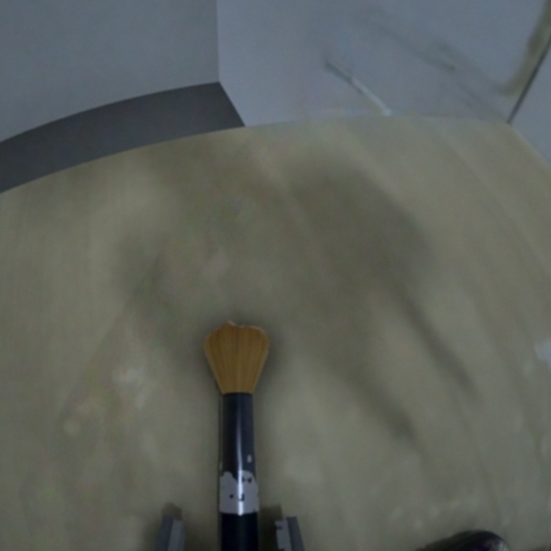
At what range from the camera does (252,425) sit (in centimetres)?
11.5

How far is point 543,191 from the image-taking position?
247mm

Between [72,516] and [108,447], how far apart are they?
0.037 metres

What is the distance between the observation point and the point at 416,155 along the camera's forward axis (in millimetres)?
237

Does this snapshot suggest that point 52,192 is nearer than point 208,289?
No

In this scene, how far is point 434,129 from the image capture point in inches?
10.53

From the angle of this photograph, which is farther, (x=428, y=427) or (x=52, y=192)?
(x=52, y=192)

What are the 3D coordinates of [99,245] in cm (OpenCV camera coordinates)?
(-9.6, -1.8, 16.6)

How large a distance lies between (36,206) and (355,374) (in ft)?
0.712

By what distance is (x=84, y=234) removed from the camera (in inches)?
6.66

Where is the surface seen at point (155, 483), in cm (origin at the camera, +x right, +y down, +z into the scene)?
(-4.6, 8.3, 10.8)

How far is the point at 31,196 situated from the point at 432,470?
28.6 cm

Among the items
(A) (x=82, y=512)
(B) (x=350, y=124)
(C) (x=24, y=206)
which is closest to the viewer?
(A) (x=82, y=512)

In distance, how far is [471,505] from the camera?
112 millimetres

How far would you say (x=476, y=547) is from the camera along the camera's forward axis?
0.086 m

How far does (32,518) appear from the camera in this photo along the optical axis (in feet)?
0.290

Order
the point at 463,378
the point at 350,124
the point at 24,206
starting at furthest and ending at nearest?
the point at 350,124
the point at 24,206
the point at 463,378

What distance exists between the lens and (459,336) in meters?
0.157

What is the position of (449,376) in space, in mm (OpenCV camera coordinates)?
(87, 48, 145)

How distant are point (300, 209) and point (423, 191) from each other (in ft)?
0.310

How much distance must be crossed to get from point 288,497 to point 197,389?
59 millimetres

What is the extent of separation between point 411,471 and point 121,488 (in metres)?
0.123

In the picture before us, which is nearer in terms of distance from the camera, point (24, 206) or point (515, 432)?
point (515, 432)
